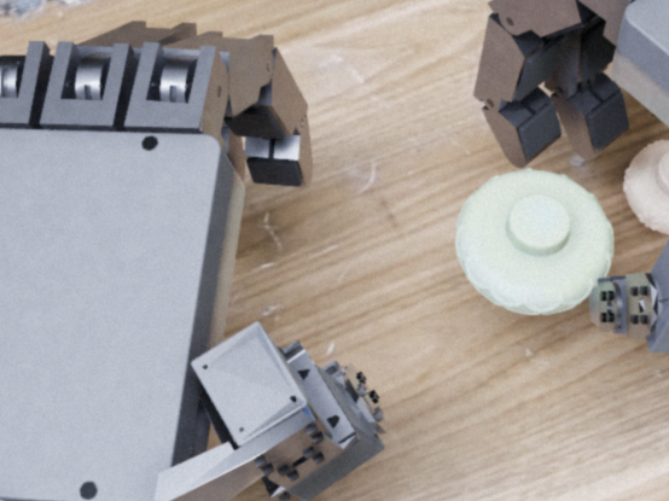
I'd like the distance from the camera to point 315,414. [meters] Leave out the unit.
0.421

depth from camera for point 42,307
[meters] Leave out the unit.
0.460

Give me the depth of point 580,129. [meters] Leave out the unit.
0.641

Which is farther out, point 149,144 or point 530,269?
point 530,269

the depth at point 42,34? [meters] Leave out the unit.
0.785

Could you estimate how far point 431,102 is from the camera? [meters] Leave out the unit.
0.771

